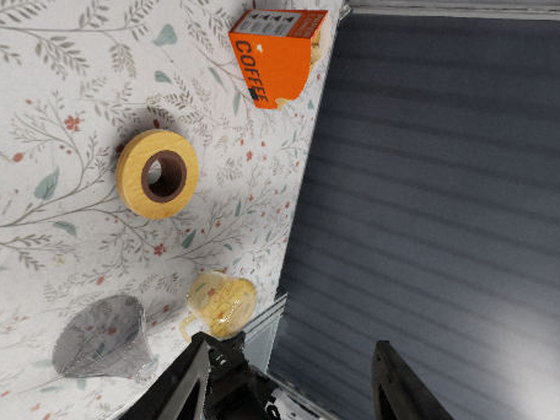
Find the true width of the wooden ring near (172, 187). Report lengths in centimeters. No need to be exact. about 10 centimeters
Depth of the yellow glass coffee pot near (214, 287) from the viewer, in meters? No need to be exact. about 0.46 meters
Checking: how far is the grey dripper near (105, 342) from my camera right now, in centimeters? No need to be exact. about 33 centimeters
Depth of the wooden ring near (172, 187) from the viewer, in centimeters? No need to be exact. about 36 centimeters
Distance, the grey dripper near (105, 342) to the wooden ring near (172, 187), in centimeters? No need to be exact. about 19 centimeters
